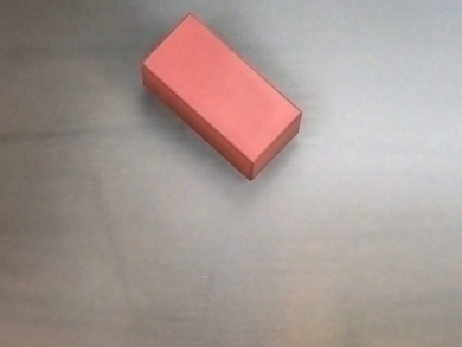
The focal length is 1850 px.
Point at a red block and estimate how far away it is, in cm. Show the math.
Location: (241, 115)
Edges: (161, 42), (280, 150)
Apparent span = sqrt((280 - 161)**2 + (150 - 42)**2) = 161 px
True span ~ 6.4 cm
Depth = focal length * true span / apparent span = 1850 * 6.4 / 161 = 73.5 cm
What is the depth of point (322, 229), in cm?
74.0
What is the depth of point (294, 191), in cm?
74.4
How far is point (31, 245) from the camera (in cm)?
74.4
